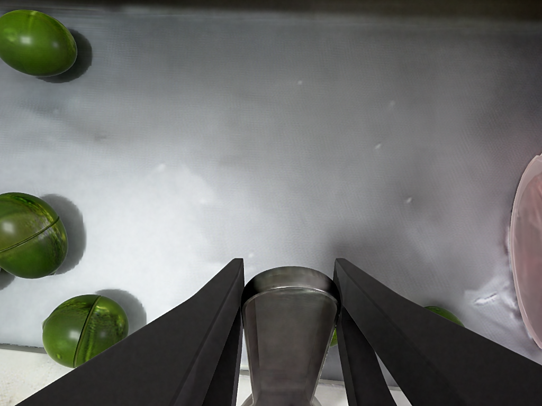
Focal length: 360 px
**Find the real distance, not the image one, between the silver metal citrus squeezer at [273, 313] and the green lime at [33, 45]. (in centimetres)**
27.6 centimetres.

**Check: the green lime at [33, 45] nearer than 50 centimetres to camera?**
Yes.

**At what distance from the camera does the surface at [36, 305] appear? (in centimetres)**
28.4 centimetres.

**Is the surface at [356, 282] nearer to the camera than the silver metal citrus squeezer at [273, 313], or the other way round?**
The surface at [356, 282].

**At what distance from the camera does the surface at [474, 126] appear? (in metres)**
0.299 metres.

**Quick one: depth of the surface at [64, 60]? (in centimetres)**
27.8 centimetres.

